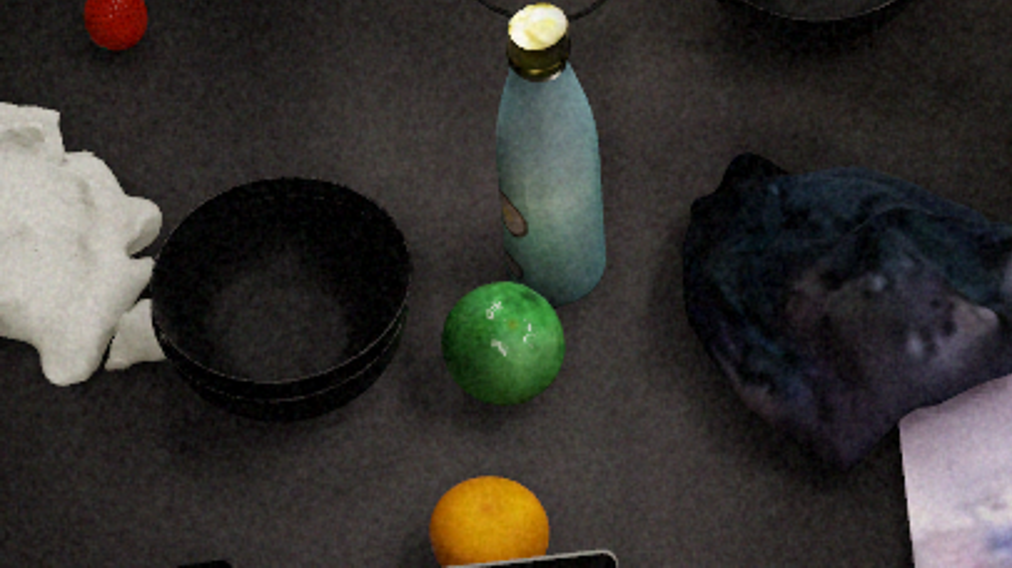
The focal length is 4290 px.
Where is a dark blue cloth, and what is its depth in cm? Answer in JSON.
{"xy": [878, 285], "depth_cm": 279.2}
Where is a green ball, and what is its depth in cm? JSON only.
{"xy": [497, 355], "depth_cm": 281.4}
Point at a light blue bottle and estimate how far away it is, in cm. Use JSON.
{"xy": [552, 242], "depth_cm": 286.5}
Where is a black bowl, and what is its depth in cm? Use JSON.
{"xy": [300, 404], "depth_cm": 280.2}
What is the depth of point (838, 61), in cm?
306.6
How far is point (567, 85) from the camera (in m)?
2.78
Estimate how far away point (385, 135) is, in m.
3.03
